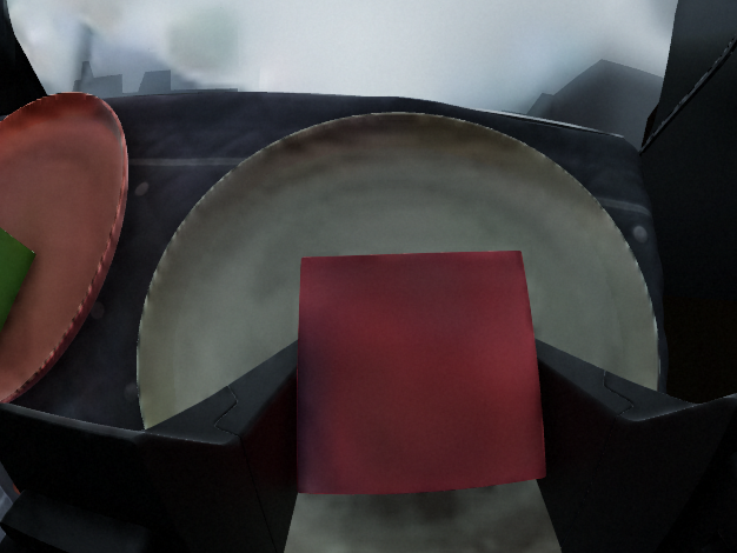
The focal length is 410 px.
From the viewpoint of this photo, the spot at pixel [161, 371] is 14.3 centimetres away.
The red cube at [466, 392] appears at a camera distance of 7.8 centimetres.
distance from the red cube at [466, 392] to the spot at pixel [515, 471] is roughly 1.9 centimetres
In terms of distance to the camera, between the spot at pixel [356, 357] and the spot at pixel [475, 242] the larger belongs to the spot at pixel [475, 242].
